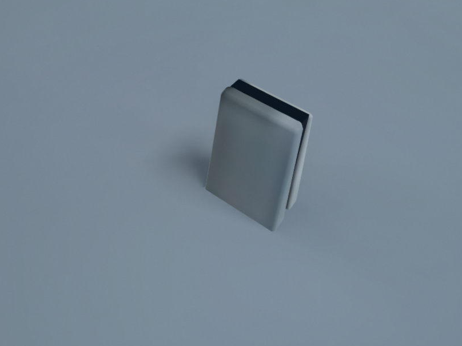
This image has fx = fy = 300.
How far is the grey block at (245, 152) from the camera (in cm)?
12.9
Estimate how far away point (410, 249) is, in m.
0.146
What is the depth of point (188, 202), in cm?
15.2
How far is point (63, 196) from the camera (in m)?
0.150
